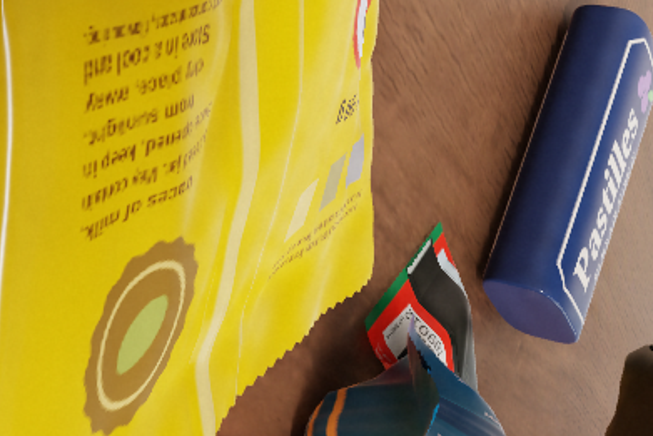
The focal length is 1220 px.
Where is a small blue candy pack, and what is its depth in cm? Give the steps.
Location: (530, 281)
Edge pixels: (523, 332), (624, 8)
Size in the image = sqrt((624 - 523)**2 + (332 - 8)**2) = 339 px
True size ~ 8.6 cm
Distance = focal length * true size / size in the image = 1220 * 8.6 / 339 = 30.9 cm
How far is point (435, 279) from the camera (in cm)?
26.9
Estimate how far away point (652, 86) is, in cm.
32.5
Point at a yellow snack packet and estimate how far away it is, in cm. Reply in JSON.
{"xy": [219, 156], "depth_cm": 14.6}
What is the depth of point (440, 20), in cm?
25.4
